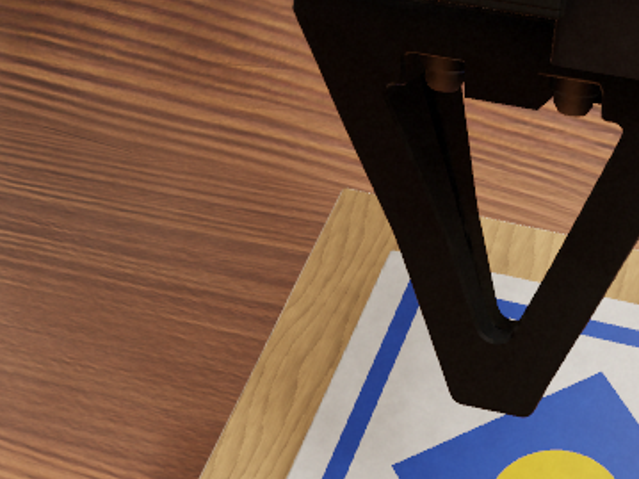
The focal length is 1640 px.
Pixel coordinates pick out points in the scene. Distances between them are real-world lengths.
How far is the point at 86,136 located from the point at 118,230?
0.046 m

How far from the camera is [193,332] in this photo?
1.634 feet

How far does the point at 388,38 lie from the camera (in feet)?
0.818

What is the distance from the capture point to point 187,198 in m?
0.534

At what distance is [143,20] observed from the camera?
594mm

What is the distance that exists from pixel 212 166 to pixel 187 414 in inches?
3.88

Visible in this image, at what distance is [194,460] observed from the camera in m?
0.468

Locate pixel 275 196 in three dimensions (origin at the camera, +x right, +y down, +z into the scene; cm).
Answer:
(-1.4, -1.4, 53.0)

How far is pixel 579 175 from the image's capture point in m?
0.521

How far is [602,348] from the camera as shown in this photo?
37.9cm

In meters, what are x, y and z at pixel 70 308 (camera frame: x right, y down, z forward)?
(-0.077, 0.022, 0.510)

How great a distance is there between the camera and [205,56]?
57.8cm

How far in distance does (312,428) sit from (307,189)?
0.548 ft

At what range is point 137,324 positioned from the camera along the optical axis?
1.649ft

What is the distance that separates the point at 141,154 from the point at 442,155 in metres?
0.288

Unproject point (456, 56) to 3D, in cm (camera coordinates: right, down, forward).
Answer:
(2.1, -2.8, 24.6)
